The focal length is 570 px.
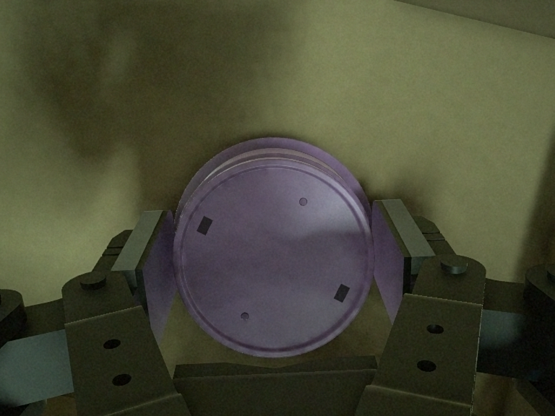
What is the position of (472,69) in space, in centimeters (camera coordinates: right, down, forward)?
(5.9, -4.2, 17.3)

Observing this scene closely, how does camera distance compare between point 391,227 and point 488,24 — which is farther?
point 488,24

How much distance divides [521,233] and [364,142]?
57 mm

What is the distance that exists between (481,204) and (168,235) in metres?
0.10

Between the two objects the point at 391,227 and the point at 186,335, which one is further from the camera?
the point at 186,335

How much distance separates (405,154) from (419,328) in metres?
0.10

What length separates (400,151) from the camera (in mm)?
175

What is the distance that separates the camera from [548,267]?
106mm

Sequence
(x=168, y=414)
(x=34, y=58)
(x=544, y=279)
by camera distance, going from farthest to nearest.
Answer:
(x=34, y=58), (x=544, y=279), (x=168, y=414)

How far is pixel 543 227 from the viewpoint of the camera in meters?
0.18

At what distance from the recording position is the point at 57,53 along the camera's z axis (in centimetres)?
16.8

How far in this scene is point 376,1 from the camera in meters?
0.17

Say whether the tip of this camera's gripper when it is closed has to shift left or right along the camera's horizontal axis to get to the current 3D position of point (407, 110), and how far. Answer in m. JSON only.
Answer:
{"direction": "right", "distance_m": 0.040}

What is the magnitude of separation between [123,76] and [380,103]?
0.08 m

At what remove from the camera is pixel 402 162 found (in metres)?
0.17

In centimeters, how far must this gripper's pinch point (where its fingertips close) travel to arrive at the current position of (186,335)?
4.8

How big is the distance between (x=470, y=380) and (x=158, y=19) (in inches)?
5.38

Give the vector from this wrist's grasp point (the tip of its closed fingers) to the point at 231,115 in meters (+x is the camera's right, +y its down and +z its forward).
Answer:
(-0.013, -0.037, 0.018)

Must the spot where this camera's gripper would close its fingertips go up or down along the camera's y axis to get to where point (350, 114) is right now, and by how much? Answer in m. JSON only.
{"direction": "up", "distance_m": 0.038}

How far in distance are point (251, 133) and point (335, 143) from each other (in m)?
0.03

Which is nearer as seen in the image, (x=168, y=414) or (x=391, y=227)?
(x=168, y=414)

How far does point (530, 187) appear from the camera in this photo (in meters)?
0.18

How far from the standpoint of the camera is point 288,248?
0.441ft

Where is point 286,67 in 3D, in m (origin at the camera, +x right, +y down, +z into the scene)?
(0.003, -0.042, 0.171)

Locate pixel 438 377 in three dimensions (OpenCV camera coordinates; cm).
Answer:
(2.0, 2.2, 7.3)

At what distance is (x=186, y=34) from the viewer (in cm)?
16.9

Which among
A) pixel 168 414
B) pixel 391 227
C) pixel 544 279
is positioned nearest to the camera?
pixel 168 414
